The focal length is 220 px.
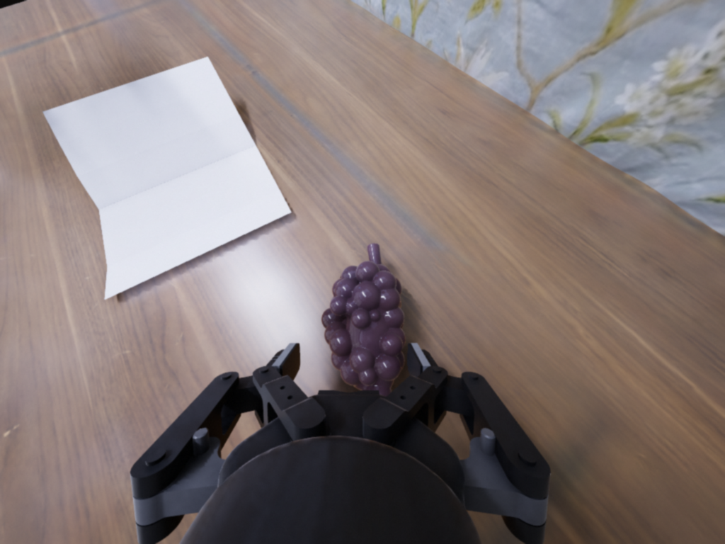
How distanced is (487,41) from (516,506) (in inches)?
19.48

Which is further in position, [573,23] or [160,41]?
[160,41]

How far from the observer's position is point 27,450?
0.636 feet

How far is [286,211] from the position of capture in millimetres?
263

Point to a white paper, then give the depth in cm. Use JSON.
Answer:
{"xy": [124, 124], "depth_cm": 28.7}

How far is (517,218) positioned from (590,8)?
225 millimetres

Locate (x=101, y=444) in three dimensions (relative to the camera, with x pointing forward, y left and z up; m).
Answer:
(0.194, 0.234, -0.155)

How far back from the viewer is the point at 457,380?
125mm

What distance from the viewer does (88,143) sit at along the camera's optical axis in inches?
11.02

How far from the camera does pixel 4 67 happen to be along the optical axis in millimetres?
408

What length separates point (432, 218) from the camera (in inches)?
10.42

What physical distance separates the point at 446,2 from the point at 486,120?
192 mm

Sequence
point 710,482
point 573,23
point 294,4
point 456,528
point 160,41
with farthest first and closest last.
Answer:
point 294,4, point 160,41, point 573,23, point 710,482, point 456,528

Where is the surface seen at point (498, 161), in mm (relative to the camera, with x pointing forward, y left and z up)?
(292, -184, 149)

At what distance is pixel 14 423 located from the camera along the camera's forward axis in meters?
0.202

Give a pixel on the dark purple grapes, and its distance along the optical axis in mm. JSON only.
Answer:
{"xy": [359, 331], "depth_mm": 174}

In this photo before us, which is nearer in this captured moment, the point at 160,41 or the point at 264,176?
the point at 264,176

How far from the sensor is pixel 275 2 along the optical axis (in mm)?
463

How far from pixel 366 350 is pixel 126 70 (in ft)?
2.126
